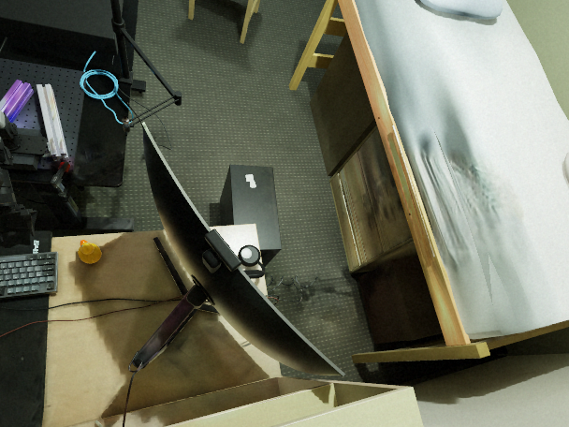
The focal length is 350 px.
Between point (x=189, y=367) and the black monitor at (x=294, y=352), the lens is nearest to the black monitor at (x=294, y=352).
In the real scene, point (x=318, y=397) and the black monitor at (x=294, y=352) are separated by 12 centimetres, point to point.
Point (x=398, y=166) is at a depth of 162 centimetres.
The range from the camera to point (x=376, y=359) is 184 centimetres.
